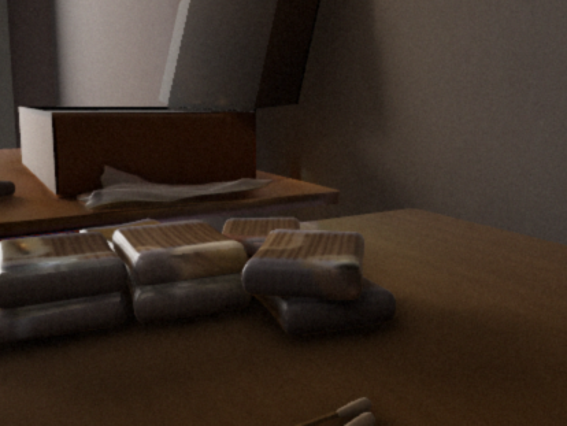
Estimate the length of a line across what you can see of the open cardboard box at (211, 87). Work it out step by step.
Physical size ≈ 34.6 cm
Edges: (68, 194), (318, 8)
Size in pixels = √((318 - 68)² + (194 - 8)²) = 312 px
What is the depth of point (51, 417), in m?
0.187
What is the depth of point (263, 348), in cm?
24.0
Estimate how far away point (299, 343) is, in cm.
24.6
